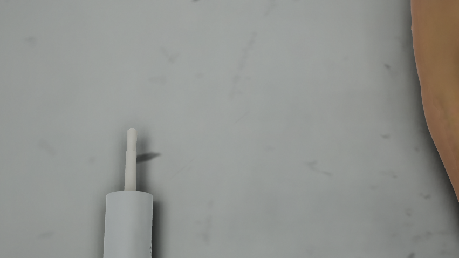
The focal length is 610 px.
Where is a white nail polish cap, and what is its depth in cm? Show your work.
Pixel: (121, 223)
Edge pixels: (105, 210), (152, 211)
Apparent size = √((152 - 105)² + (211 - 210)²) = 47 px
Actual size ≈ 1.5 cm
Depth = focal length · actual size / apparent size = 610 · 1.5 / 47 = 19.5 cm
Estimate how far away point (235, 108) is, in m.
0.225
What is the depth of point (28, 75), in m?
0.236
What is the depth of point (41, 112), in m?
0.230
